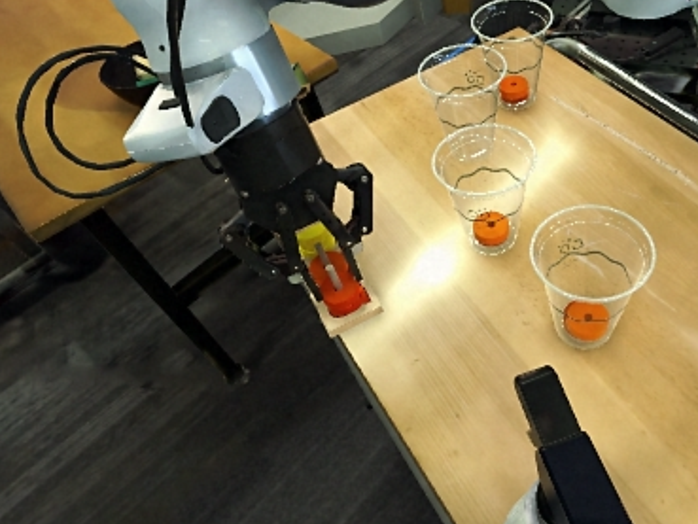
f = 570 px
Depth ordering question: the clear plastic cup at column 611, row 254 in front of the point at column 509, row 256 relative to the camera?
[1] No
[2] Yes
2
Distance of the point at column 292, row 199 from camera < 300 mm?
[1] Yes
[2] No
2
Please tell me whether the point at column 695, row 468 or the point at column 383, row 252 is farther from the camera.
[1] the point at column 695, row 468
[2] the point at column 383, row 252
2
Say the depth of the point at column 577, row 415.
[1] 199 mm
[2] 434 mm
2
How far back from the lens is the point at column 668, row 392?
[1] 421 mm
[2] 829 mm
1
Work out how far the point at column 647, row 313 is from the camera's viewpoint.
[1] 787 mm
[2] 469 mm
2
